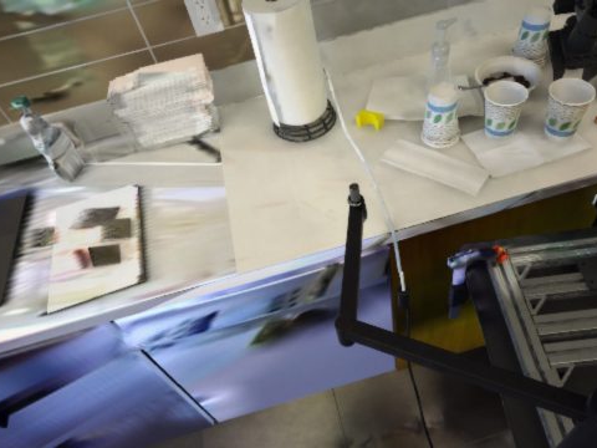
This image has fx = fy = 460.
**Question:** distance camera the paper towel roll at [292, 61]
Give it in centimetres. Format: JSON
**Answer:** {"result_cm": 99.7}

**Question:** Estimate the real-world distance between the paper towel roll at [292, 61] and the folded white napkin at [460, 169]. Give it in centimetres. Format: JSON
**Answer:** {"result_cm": 43.6}

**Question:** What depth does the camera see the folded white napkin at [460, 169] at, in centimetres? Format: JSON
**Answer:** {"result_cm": 99.3}

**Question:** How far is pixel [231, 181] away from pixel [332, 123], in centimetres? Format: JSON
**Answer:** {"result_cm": 29.5}

